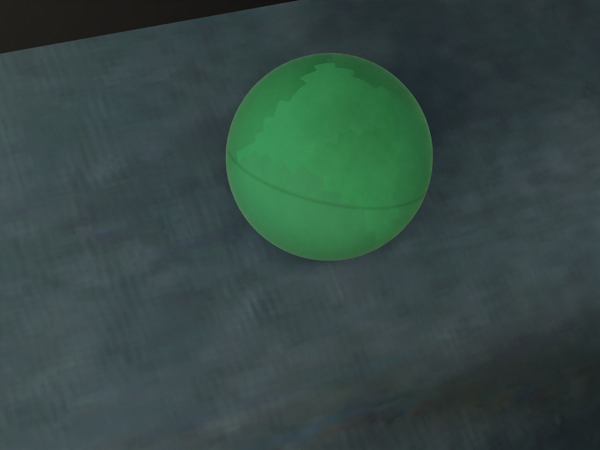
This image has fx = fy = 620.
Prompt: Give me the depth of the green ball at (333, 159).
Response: roughly 16.9 cm

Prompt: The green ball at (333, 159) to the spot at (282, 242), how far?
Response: roughly 3.4 cm

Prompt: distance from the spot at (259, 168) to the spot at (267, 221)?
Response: roughly 1.7 cm

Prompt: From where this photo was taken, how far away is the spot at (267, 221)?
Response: roughly 18.3 cm

